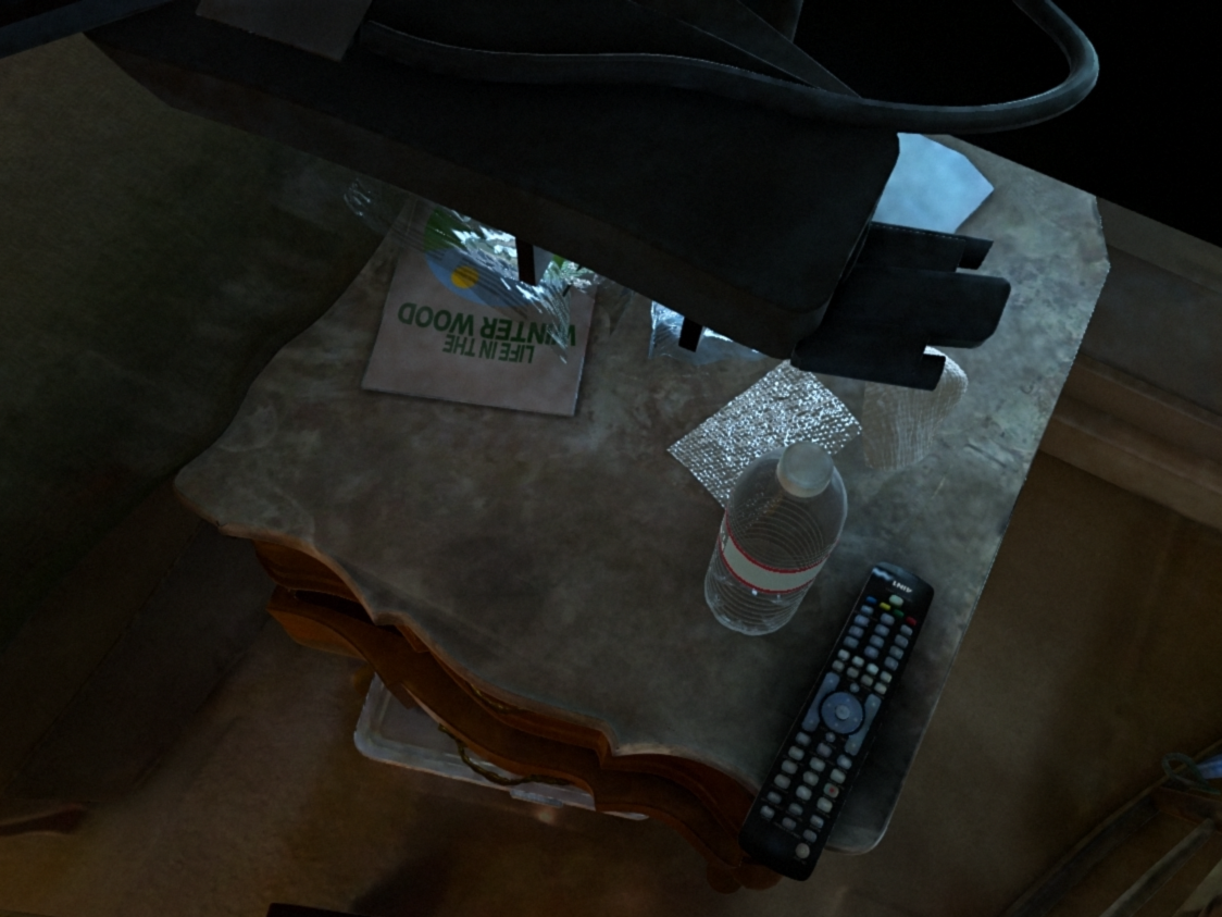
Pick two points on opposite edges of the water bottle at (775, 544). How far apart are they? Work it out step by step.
Real size: about 6.1 cm
Endpoints: (722, 521), (822, 565)
Size in pixels = sqrt((822 - 722)^2 + (565 - 521)^2) = 109 px
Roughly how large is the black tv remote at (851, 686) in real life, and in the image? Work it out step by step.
Real size: about 21.1 cm
Endpoints: (768, 868), (906, 570)
Size in pixels = sqrt((906 - 768)^2 + (868 - 570)^2) = 328 px
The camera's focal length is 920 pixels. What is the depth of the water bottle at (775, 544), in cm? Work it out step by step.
Distance from the camera = focal length * real size / size in pixels = 920 * 6.1 / 109 = 51.5 cm
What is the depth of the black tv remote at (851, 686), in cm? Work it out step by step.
Distance from the camera = focal length * real size / size in pixels = 920 * 21.1 / 328 = 59.2 cm
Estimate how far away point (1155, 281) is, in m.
1.05
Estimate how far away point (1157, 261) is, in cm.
100.0
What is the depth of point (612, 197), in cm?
13.7
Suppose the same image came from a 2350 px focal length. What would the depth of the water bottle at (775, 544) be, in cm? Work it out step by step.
Distance from the camera = focal length * real size / size in pixels = 2350 * 6.1 / 109 = 131.5 cm
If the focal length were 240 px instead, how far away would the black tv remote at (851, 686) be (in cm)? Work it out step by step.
Distance from the camera = focal length * real size / size in pixels = 240 * 21.1 / 328 = 15.4 cm
